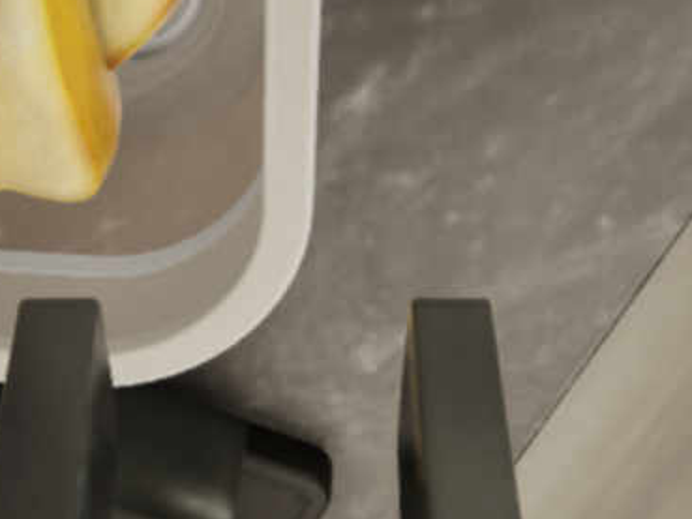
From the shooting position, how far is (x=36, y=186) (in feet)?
0.65

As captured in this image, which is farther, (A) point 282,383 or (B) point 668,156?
(A) point 282,383

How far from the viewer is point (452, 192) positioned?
9.66 inches

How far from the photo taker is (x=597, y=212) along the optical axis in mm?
247

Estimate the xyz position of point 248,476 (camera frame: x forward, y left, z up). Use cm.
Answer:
(27.3, 2.0, -4.4)

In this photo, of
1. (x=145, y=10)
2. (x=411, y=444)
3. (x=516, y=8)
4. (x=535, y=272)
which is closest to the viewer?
(x=411, y=444)

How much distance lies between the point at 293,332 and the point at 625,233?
0.214ft

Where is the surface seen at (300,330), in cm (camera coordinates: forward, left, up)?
(26.5, 0.9, -1.4)

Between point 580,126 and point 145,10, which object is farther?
point 580,126

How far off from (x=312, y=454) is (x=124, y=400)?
0.04 m

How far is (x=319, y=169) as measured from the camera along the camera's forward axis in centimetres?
24.4

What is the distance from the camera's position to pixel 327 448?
0.926 feet

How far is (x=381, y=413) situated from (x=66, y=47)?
0.12 metres

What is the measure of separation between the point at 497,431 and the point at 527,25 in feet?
0.42

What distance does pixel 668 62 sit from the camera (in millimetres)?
230

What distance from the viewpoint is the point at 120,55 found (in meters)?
0.20

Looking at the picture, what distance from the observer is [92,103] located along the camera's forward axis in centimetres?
19.6

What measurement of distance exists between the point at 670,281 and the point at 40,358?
1.25 m

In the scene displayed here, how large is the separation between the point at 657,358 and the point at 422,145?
1.17 m

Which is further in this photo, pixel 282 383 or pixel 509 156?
pixel 282 383

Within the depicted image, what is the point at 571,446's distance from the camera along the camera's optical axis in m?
1.44

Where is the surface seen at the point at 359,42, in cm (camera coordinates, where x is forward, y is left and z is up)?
(22.9, -0.2, 3.6)

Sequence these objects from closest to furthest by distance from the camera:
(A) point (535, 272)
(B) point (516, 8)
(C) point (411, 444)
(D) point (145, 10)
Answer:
1. (C) point (411, 444)
2. (D) point (145, 10)
3. (B) point (516, 8)
4. (A) point (535, 272)
